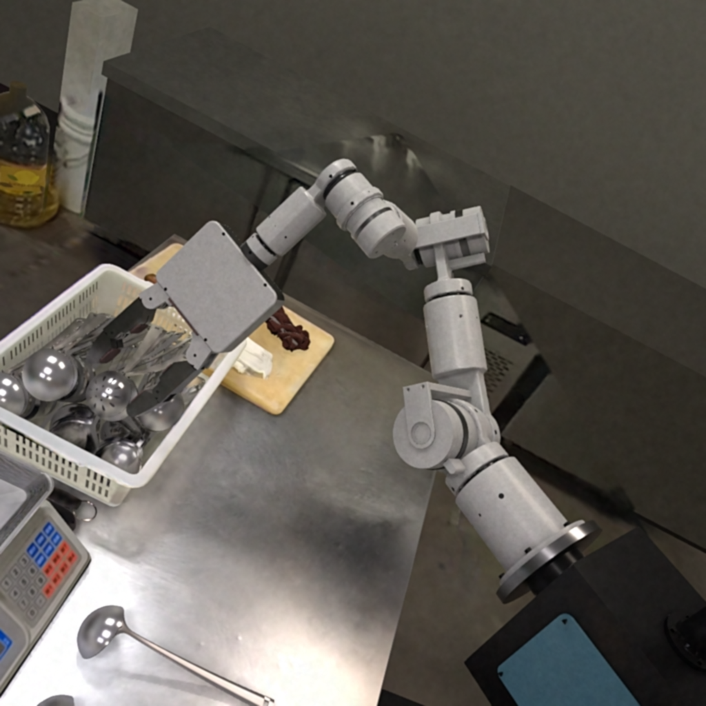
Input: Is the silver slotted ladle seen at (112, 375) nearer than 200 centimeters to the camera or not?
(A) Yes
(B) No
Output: (A)
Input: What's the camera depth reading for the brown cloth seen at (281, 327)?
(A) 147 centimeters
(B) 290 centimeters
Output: (A)
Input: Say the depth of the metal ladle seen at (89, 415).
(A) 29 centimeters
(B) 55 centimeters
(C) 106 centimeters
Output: (C)
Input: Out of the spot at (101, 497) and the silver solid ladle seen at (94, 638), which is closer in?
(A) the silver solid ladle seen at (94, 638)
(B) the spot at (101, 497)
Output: (A)
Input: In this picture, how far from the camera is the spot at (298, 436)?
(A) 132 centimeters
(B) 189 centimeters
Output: (A)
